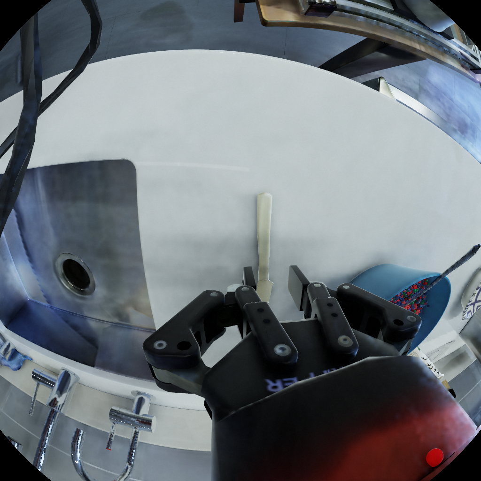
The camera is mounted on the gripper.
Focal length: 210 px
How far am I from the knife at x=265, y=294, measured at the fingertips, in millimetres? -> 41 mm.
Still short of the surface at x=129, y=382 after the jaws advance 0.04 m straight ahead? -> Yes.
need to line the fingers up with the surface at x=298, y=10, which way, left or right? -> Right.
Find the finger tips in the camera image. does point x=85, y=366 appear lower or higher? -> Lower.
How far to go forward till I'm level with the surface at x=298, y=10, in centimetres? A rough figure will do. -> 8 cm.
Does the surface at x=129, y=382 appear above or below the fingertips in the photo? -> Below.
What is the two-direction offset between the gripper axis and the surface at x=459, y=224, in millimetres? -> Right by 293 mm / up by 47 mm.
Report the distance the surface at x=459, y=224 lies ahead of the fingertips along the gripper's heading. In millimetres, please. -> 17 mm.
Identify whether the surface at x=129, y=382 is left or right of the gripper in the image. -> Left.
